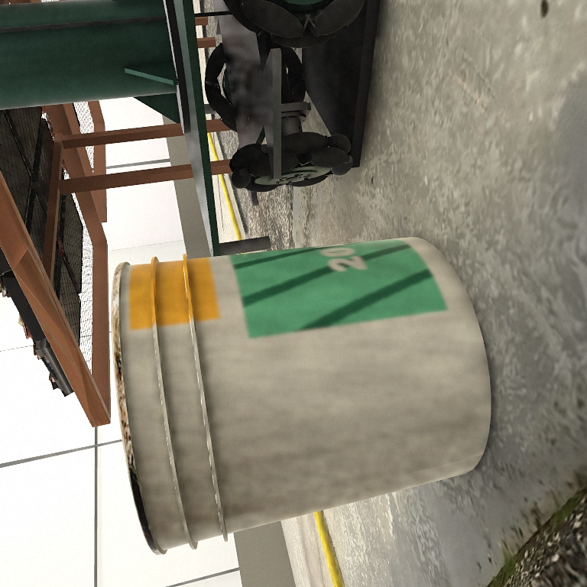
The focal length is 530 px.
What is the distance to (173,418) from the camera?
48.3 cm

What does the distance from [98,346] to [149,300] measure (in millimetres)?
1621

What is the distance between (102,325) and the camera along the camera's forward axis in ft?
6.863

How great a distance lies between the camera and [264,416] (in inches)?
19.68

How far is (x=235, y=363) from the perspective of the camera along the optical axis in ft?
1.646

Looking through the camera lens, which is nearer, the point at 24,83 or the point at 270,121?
the point at 270,121

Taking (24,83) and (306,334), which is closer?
(306,334)

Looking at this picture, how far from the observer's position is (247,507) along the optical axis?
1.740ft

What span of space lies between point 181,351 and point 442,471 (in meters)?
0.319

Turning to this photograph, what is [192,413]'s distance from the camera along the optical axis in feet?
1.596

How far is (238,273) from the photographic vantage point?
1.862ft

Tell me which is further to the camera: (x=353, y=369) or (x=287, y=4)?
(x=287, y=4)

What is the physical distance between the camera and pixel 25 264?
1267 mm

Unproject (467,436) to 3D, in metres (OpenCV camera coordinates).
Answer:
(0.183, 0.151, 0.561)

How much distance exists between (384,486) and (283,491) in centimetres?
12.0

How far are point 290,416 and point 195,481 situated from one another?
0.107 meters

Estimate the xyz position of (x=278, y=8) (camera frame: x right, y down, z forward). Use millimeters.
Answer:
(-16, -315, 591)
